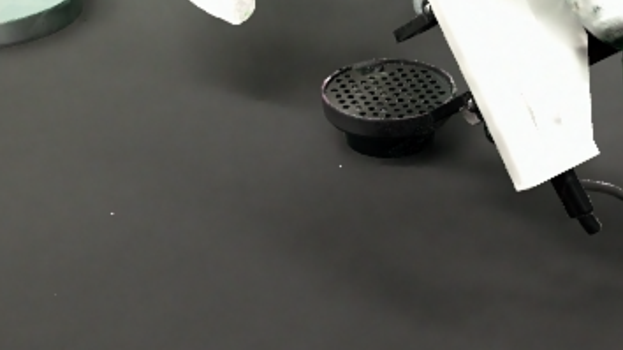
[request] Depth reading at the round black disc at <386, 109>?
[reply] That's 842 millimeters.
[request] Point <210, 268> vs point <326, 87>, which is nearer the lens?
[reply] Point <210, 268> is the nearer one.
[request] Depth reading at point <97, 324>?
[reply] 716 millimeters.
